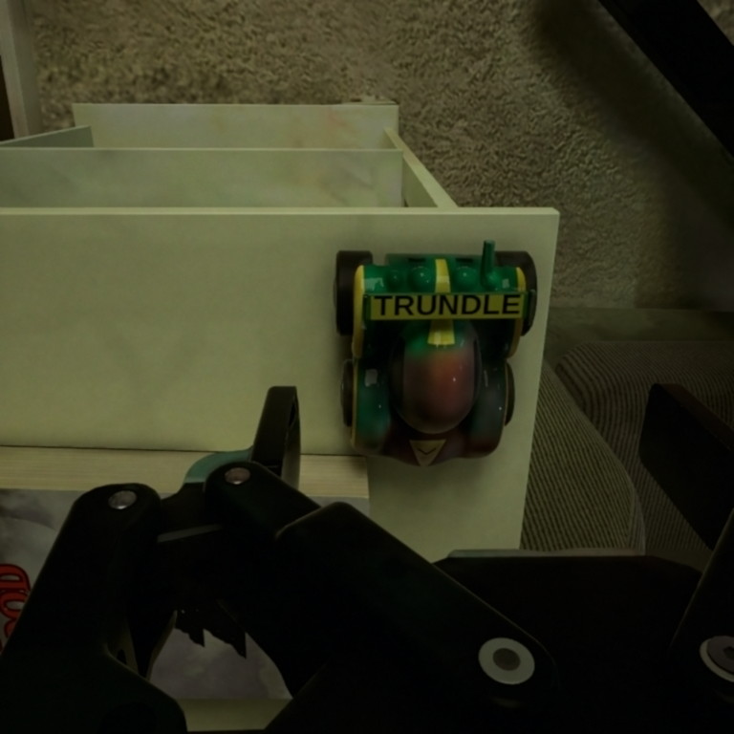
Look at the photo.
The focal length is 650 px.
Input: what is distance between the point at (313, 557) and the toy car seen at (450, 325)
In cm, please. Round it.
Output: The distance from the point at (313, 557) to the toy car seen at (450, 325) is 12 cm.
Input: i need the depth for the toy car seen at (450, 325)
In cm, please. Round it.
Output: In camera coordinates, the toy car seen at (450, 325) has a depth of 19 cm.
Input: Along the viewing direction, how far away is the point at (191, 280)? In cm, please. Round it.
Output: The point at (191, 280) is at a depth of 23 cm.
